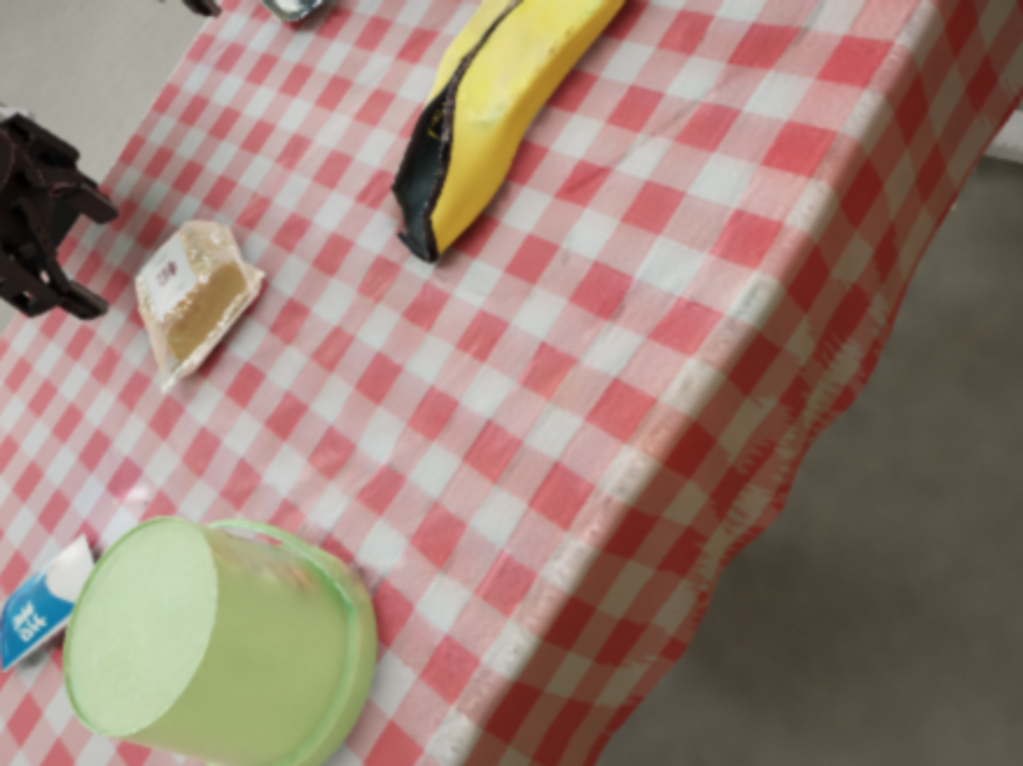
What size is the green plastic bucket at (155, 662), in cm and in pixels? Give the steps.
Actual size ≈ 16.1 cm
Edge pixels: (75, 601), (342, 670)
Size in the image = √((342 − 75)² + (670 − 601)²) = 276 px
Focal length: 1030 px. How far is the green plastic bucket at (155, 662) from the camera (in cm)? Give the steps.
Distance from the camera = focal length × actual size ÷ size in the image = 1030 × 16.1 ÷ 276 = 60.1 cm
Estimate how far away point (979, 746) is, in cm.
106.9
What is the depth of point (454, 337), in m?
0.68
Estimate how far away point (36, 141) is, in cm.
75.9
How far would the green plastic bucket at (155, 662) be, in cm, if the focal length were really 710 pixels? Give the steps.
Distance from the camera = focal length × actual size ÷ size in the image = 710 × 16.1 ÷ 276 = 41.4 cm
